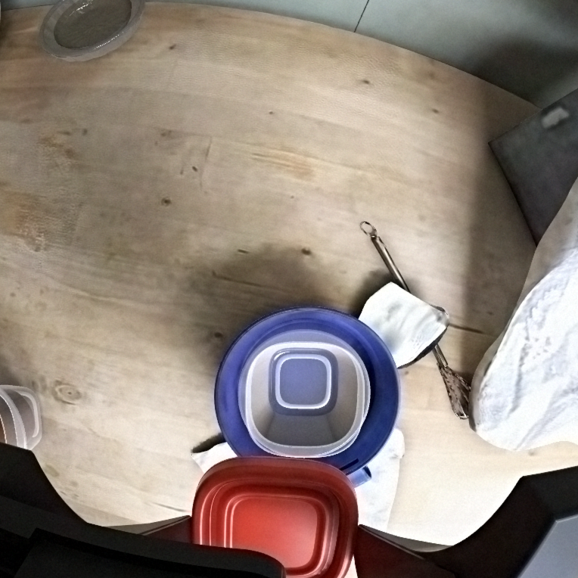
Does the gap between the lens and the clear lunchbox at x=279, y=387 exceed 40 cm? Nope.
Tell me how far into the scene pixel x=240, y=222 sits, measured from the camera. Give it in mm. 265 mm.
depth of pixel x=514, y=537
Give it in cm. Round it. 4 cm.
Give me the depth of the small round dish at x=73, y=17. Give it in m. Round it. 0.25 m.
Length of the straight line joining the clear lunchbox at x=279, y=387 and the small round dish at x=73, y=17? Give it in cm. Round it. 37 cm.
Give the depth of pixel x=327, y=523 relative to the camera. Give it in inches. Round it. 5 in.
